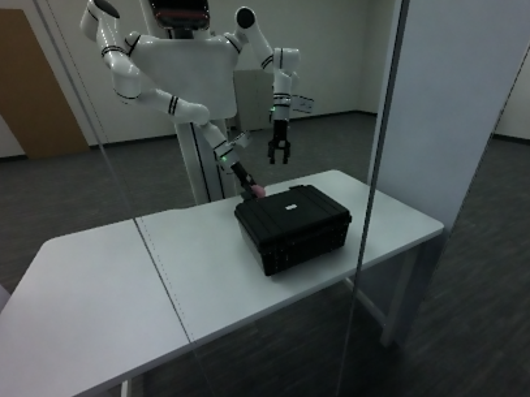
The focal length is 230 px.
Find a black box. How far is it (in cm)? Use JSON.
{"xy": [285, 237], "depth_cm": 54.6}
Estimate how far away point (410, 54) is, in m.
0.742
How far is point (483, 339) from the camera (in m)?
1.183
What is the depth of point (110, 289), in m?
0.590
